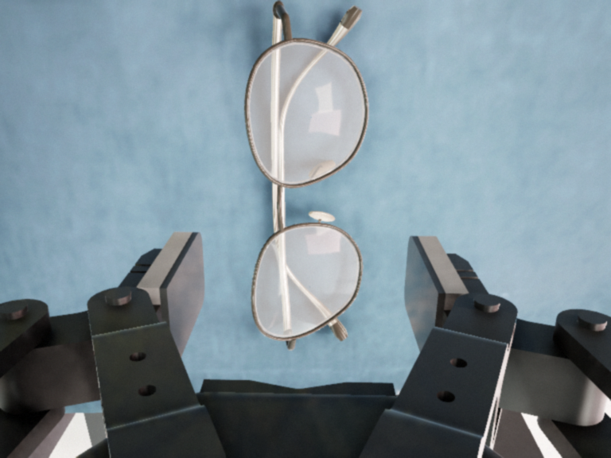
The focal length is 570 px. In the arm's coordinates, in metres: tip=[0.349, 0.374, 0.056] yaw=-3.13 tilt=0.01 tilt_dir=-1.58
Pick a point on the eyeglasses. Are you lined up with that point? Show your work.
Eyeglasses: pixel (275, 105)
Spot straight below the gripper: (308, 184)
Error right in the picture ≈ -0.012 m
Error up in the picture ≈ 0.036 m
Picture right, in the arm's axes = (cos(yaw), sin(yaw)) = (cos(-3.13), sin(-3.13)) = (-1.000, -0.012)
Picture up, in the arm's axes = (-sin(yaw), cos(yaw)) = (0.012, -1.000)
Move = error right * picture right + error up * picture up = -0.012 * (-1.000, -0.012) + 0.036 * (0.012, -1.000) = (0.012, -0.036) m
New position = tip + move = (0.349, 0.374) + (0.012, -0.036) = (0.361, 0.338) m
Length of the move = sqrt(0.012^2 + (-0.036)^2) = 0.038 m
Lined up (within 0.02 m)? 0.038 >= 0.02, so no
